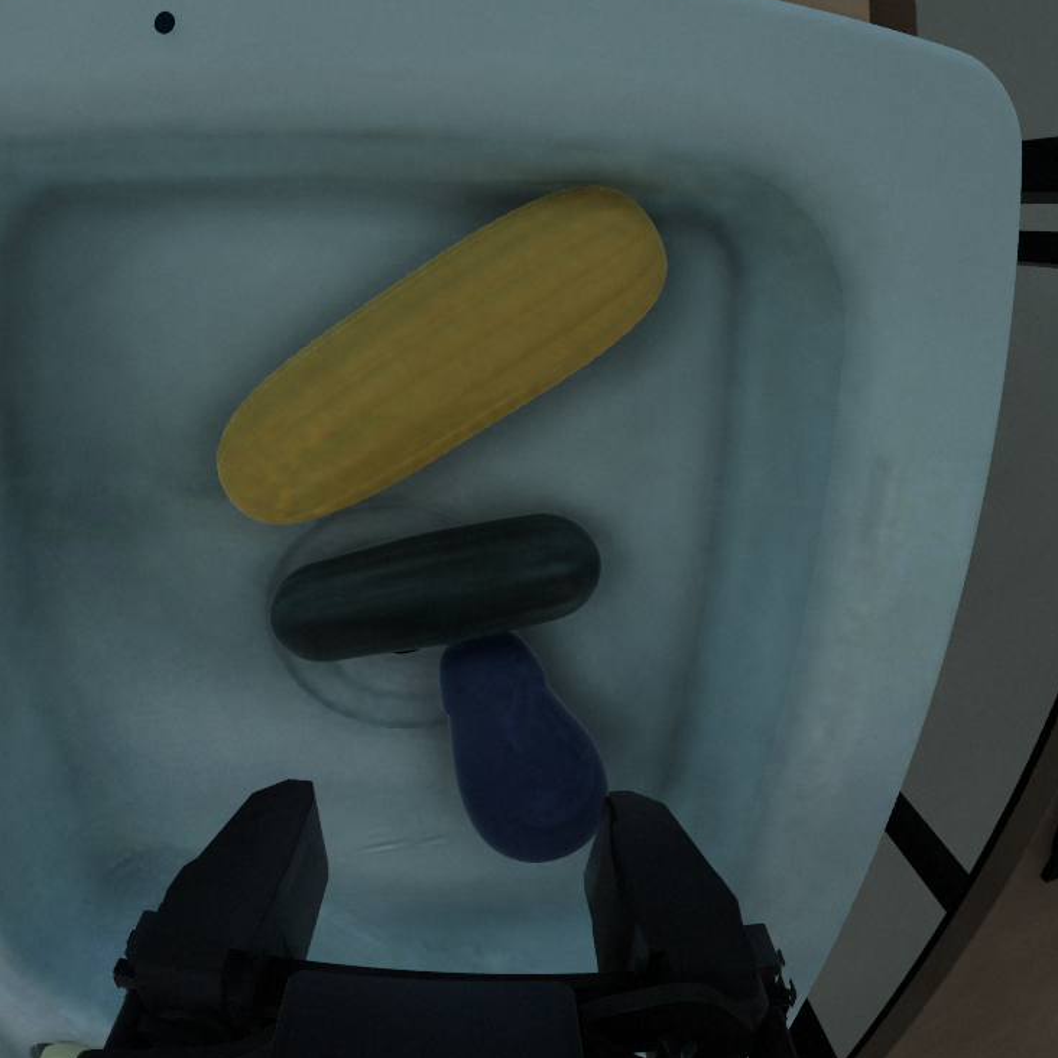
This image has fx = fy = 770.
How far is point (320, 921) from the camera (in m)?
0.180
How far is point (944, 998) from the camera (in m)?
0.304
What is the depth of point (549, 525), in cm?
15.2
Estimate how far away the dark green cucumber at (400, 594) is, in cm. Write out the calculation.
Actual size: about 6.9 cm
Edge pixels: (270, 621), (599, 555)
Size in pixels = sqrt((599 - 270)^2 + (621 - 555)^2) = 336 px
Distance from the camera = focal length * actual size / size in pixels = 770 * 6.9 / 336 = 15.8 cm
